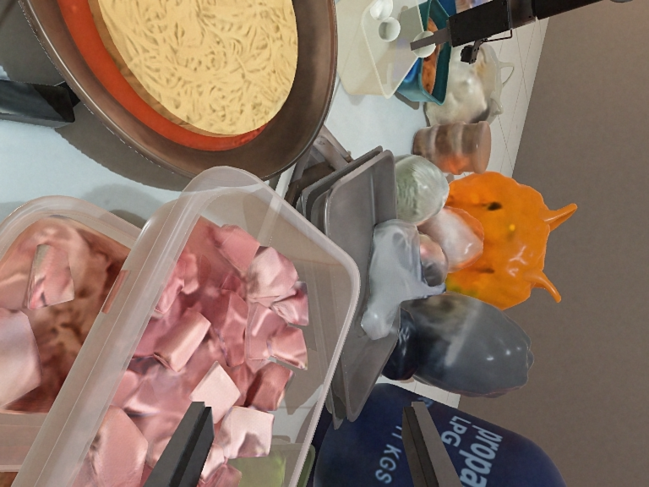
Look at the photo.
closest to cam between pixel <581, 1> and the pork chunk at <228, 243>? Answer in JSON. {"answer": "pork chunk at <228, 243>"}
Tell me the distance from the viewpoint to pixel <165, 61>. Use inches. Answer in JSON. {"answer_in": 14.4}
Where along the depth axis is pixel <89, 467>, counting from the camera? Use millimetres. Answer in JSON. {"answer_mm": 274}
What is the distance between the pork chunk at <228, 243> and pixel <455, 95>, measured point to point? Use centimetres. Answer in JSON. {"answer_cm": 76.6}
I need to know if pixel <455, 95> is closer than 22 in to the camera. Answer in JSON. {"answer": false}
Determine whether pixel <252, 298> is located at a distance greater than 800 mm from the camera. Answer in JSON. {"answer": false}
